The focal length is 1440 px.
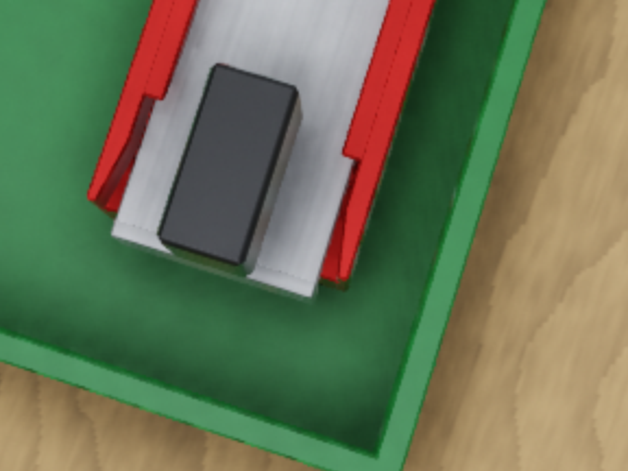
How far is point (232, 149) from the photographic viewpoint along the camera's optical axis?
13.7cm

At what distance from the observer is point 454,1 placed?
0.163 metres

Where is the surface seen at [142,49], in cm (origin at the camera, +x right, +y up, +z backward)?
(-1.8, 1.9, -14.8)

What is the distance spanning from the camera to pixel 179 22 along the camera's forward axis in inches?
5.82

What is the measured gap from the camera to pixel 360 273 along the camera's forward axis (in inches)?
6.30

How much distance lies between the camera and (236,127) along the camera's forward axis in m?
0.137

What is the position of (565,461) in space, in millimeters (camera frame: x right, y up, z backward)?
(27, -25, -160)

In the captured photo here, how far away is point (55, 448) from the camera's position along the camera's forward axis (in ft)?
0.530

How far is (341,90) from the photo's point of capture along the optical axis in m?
0.150

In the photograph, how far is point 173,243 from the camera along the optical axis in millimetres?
136

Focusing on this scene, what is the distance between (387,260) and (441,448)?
0.021 m

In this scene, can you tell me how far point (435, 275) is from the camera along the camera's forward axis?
14.7 centimetres

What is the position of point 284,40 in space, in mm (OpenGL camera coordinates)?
(-3, 20, -151)
